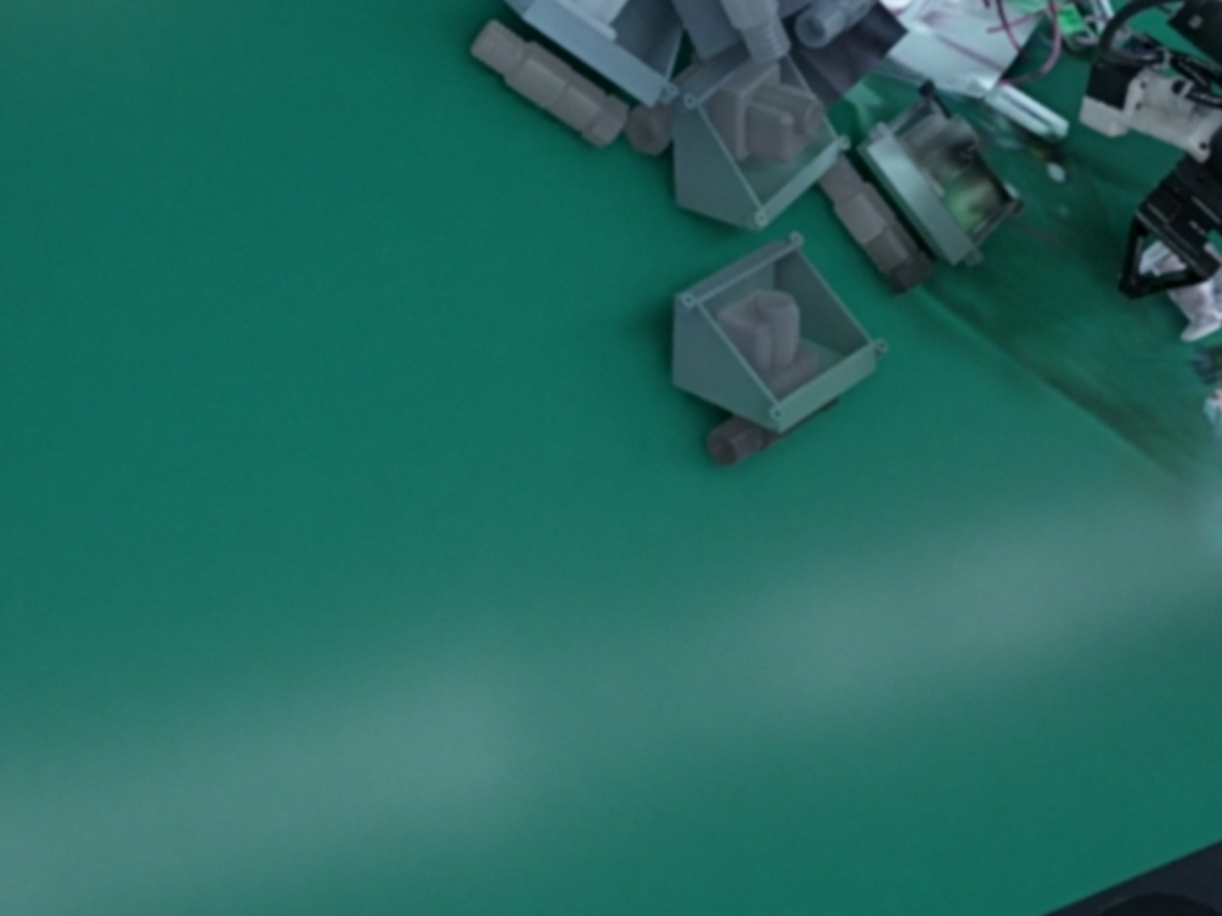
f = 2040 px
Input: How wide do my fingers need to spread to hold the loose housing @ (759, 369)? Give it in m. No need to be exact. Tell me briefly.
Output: The breadth of the loose housing @ (759, 369) is about 0.10 metres.
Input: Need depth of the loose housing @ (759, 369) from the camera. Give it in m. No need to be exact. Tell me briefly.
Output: Seen from the camera, the loose housing @ (759, 369) lies at a depth of 1.08 metres.
